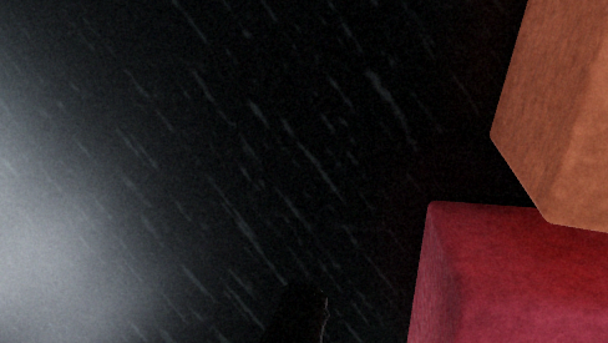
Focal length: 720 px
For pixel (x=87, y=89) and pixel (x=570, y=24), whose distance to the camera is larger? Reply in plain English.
Pixel (x=87, y=89) is further away.
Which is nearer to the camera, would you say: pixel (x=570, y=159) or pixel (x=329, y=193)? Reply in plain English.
Closer: pixel (x=570, y=159)
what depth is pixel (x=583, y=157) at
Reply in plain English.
The camera is 9.7 cm from pixel (x=583, y=157).
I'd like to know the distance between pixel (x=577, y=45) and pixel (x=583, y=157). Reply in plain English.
About 1.6 cm, straight-line.
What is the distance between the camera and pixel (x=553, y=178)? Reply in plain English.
Approximately 10.0 cm.
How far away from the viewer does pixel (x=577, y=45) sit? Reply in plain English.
I'd say 9.9 cm.
